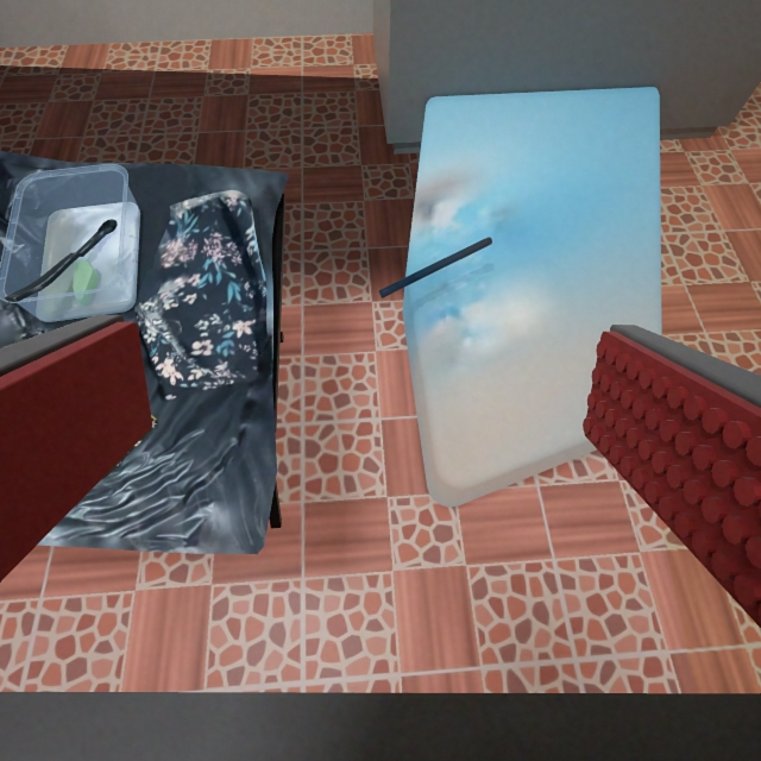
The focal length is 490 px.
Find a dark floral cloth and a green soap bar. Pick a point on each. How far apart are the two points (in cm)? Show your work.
Dark floral cloth: at (200, 280), depth ~ 59.3 cm
Green soap bar: at (86, 271), depth ~ 57.3 cm
Offset in the image plane ~ 12.7 cm
Depth offset = 59.3 - 57.3 = 2.0 cm
Distance = sqrt(offset in the image plane**2 + depth offset**2) = sqrt(12.7**2 + 2.0**2) = 12.9 cm
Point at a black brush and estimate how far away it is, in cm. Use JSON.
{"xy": [35, 287], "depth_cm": 52.0}
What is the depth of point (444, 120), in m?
1.098
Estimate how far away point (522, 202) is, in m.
0.988
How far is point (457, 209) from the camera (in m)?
0.977
